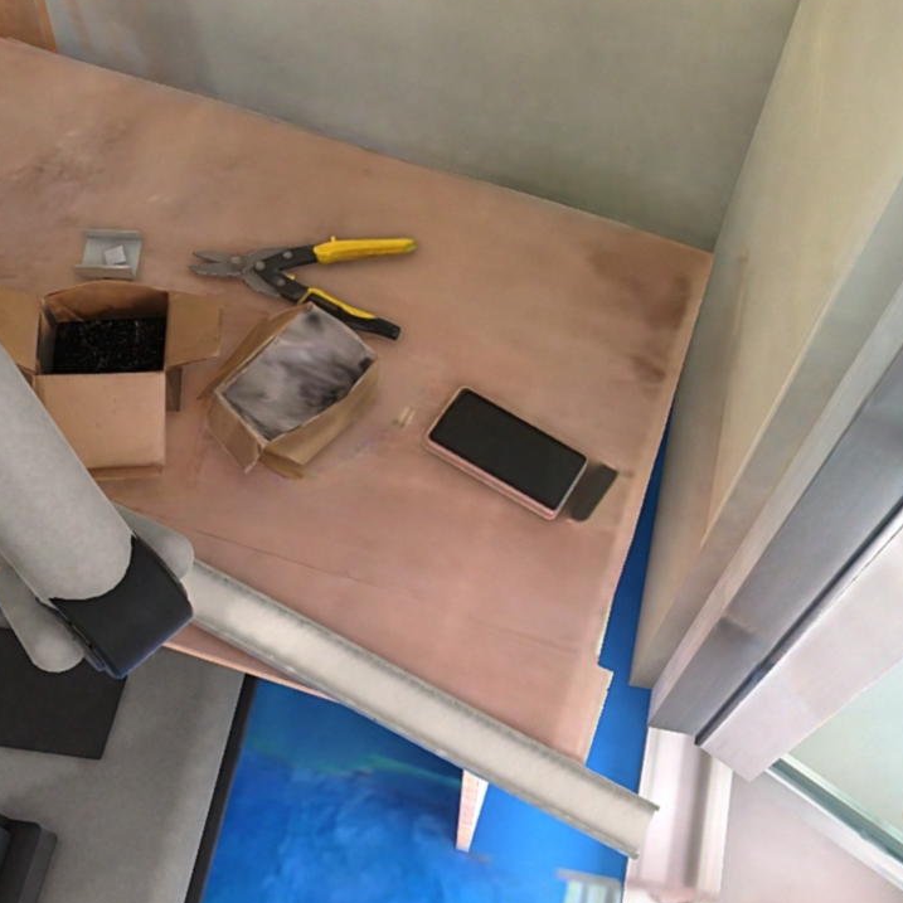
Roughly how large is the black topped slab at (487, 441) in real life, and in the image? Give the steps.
Actual size ≈ 15.9 cm
Endpoints: (439, 413), (571, 490)
Apparent size = sqrt((571 - 439)^2 + (490 - 413)^2) = 153 px
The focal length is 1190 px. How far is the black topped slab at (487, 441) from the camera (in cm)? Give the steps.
Depth = focal length * actual size / apparent size = 1190 * 15.9 / 153 = 123.7 cm
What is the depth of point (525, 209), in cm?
140.0
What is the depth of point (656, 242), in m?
1.414
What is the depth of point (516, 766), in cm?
110.3
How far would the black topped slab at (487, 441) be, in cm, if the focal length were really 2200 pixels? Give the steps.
Depth = focal length * actual size / apparent size = 2200 * 15.9 / 153 = 228.6 cm
